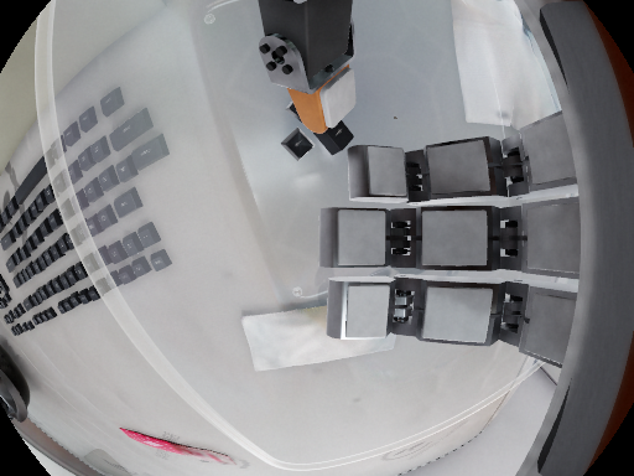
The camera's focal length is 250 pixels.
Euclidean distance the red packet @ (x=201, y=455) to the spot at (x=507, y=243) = 58.4 cm
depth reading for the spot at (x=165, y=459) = 34.8 cm
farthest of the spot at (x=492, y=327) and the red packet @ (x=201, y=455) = the red packet @ (x=201, y=455)
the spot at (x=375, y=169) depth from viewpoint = 12.1 cm
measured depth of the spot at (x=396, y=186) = 12.2 cm
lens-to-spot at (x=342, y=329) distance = 11.1 cm
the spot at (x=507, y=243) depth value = 9.6 cm
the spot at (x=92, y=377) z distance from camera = 22.3 cm
